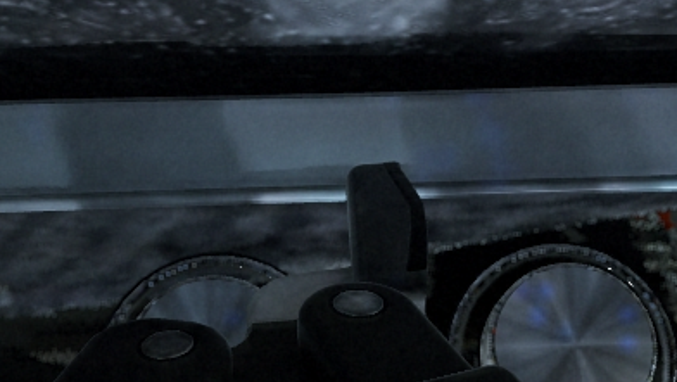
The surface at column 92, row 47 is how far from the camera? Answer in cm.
22.1 cm.
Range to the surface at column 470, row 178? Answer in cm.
21.4 cm.
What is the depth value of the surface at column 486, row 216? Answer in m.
0.212 m.
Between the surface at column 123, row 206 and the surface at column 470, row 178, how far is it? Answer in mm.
58 mm.
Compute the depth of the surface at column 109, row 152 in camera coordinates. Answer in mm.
214 mm.
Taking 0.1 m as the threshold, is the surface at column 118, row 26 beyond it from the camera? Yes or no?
Yes.
